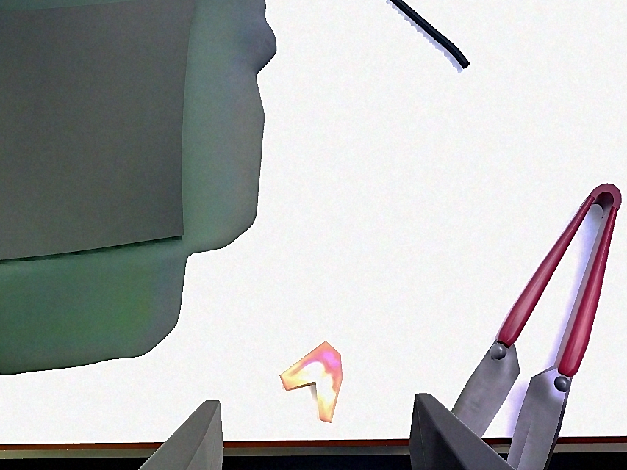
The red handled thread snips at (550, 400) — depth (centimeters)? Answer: 14.8 cm
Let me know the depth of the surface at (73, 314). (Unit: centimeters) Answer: 17.1 cm
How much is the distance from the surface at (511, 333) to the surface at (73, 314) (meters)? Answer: 0.131 m
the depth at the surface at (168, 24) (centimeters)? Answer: 21.2 cm
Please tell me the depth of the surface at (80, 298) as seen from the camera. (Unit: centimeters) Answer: 17.3 cm
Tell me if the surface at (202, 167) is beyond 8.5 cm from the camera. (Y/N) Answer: Y
